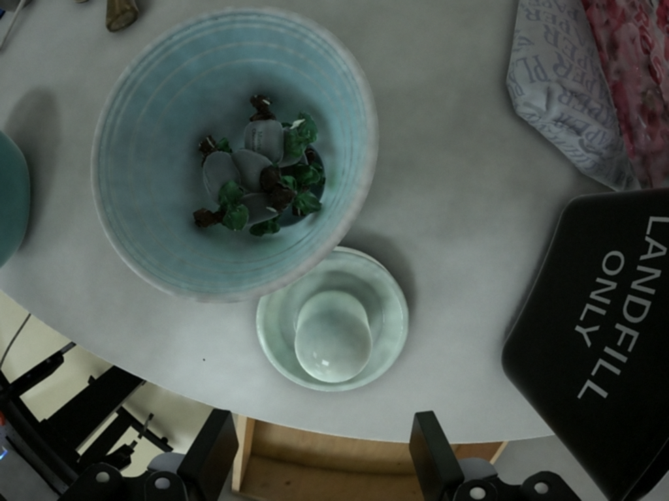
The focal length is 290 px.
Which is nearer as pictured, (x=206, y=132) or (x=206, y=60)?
(x=206, y=60)

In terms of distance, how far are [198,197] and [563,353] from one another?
231 mm

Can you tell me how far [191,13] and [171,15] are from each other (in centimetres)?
2.1

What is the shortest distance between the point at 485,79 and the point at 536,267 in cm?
15.7

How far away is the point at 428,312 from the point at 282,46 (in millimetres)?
188

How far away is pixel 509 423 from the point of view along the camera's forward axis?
222mm

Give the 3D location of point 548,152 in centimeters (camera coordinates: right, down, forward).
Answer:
(17.9, -8.2, 18.6)

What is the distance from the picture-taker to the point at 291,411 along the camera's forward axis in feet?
0.693

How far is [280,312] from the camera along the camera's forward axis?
0.188m

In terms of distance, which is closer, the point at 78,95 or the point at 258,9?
the point at 258,9

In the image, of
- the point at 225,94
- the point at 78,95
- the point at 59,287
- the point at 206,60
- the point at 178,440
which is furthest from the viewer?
the point at 178,440

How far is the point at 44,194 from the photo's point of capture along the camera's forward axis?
0.181 metres

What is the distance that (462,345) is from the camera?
0.676 feet

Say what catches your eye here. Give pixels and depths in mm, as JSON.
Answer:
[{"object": "ping pong paddle", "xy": [121, 10], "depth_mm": 138}]

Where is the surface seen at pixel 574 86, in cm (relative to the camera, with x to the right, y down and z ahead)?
(17.5, -12.0, 13.4)

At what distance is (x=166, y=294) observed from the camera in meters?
0.196

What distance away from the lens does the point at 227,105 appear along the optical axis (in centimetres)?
12.4

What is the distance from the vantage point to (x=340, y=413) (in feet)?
0.696
